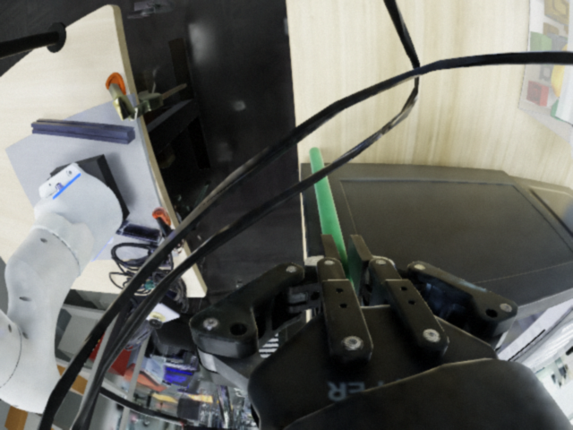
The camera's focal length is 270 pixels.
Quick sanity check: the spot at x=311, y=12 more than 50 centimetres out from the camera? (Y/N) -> N
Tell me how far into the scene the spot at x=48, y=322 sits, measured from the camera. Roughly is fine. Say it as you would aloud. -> Twenty-four centimetres
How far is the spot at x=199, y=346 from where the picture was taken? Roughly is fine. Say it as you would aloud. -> Eight centimetres
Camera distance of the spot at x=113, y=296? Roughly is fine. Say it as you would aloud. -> One hundred fifty-two centimetres
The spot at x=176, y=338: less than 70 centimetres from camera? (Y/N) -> N
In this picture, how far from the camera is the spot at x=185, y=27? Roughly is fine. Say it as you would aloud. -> Ninety-one centimetres
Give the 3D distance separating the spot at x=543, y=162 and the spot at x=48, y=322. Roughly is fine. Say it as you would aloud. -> Eighty-five centimetres
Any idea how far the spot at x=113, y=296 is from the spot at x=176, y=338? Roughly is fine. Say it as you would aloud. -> Fifty-four centimetres
